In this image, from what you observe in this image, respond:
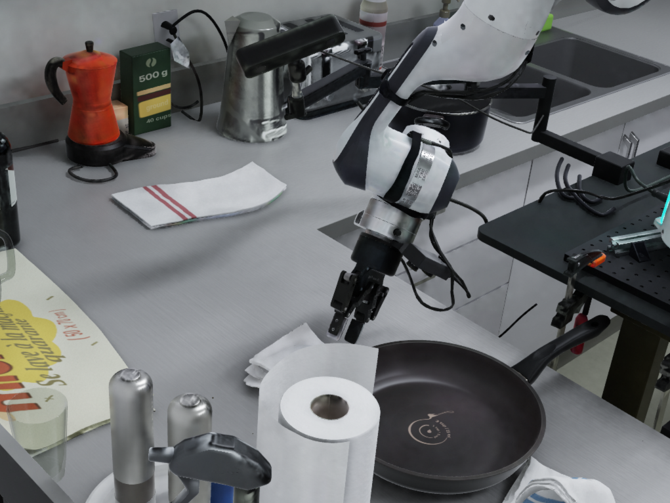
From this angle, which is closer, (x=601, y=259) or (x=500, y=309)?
(x=601, y=259)

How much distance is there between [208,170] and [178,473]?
1.27 m

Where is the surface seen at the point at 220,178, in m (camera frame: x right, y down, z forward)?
(-0.241, -0.153, 2.065)

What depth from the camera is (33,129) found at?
2131 millimetres

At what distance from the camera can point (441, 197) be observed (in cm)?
140.8

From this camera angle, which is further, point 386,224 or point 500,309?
point 500,309

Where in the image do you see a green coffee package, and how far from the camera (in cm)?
(153,104), 224.0 cm

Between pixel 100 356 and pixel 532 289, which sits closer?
pixel 100 356

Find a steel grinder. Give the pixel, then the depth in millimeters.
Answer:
(130, 431), 1137 millimeters

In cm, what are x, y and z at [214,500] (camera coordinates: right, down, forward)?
(-14.7, 30.3, 119.4)

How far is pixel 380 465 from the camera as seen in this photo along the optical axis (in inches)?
50.27

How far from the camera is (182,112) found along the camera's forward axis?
92.37 inches

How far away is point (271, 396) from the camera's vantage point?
1086 millimetres

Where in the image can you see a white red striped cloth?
[231, 190]

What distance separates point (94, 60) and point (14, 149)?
280 millimetres

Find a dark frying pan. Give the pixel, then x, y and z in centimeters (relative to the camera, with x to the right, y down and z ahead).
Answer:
(493, 421), at (23.6, 25.2, 144.8)

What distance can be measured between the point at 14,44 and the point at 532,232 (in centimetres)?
112.9

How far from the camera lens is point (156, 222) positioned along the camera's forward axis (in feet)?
6.17

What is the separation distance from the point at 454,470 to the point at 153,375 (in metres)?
0.48

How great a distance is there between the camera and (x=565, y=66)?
10.552 feet

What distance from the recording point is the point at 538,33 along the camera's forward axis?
129.2 cm
